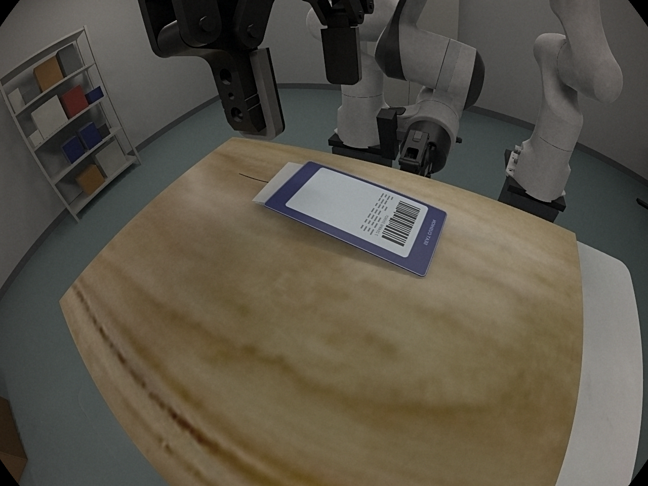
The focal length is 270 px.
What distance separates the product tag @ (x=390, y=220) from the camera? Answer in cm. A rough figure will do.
Its depth is about 16 centimeters.
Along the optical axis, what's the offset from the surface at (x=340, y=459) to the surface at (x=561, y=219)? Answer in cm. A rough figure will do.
It's 130 centimeters farther away.
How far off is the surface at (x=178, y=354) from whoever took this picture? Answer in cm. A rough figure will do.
The camera is 12 centimeters from the surface at (x=178, y=354).
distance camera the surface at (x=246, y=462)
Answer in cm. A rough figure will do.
The depth is 8 centimeters.
